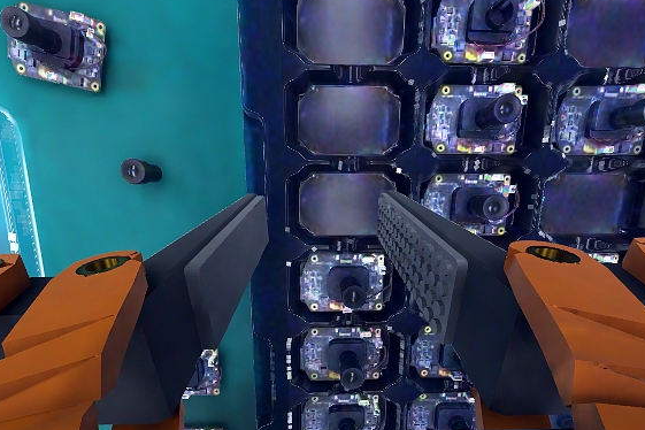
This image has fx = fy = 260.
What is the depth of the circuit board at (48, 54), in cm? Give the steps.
True size: about 4.0 cm
Endpoints: (43, 80), (59, 10)
Size in the image = sqrt((59 - 43)^2 + (80 - 10)^2) = 72 px
Distance from the camera = focal length * true size / size in the image = 260 * 4.0 / 72 = 14.4 cm
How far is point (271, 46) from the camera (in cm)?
13.8
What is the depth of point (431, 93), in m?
0.15
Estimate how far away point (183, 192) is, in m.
0.17
